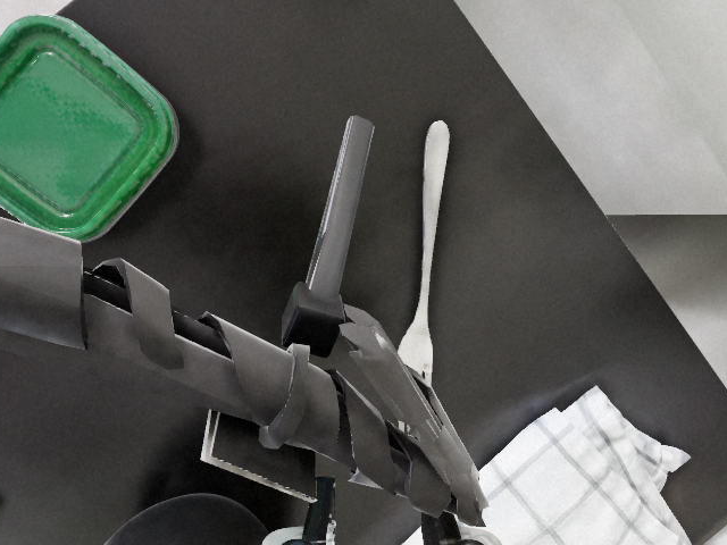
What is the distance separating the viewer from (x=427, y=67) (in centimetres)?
29.1

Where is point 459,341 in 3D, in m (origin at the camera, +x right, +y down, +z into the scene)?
(0.058, 0.042, 0.311)

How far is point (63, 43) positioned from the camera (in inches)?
9.43

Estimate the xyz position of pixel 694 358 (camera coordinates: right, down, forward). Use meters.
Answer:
(0.213, 0.055, 0.329)

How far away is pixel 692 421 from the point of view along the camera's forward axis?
33.4 centimetres

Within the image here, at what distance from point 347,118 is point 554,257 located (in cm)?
15.0

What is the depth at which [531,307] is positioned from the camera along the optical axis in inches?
12.35

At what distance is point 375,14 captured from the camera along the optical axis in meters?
0.285

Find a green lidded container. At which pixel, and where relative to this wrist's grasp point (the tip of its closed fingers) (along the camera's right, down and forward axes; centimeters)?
(174, 145), offset (-9.9, -14.5, 7.0)

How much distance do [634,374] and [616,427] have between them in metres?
0.044

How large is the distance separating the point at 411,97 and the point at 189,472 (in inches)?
10.03

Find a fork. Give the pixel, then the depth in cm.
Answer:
(416, 341), 30.6 cm

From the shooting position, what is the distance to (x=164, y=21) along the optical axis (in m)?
0.274

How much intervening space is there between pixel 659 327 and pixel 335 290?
32.0 cm

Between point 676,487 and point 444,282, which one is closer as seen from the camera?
point 444,282

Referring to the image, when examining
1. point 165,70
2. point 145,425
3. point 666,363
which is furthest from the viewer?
point 666,363

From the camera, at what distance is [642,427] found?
33.1 cm

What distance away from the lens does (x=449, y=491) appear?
2.54 inches

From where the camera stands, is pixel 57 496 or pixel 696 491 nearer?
pixel 57 496
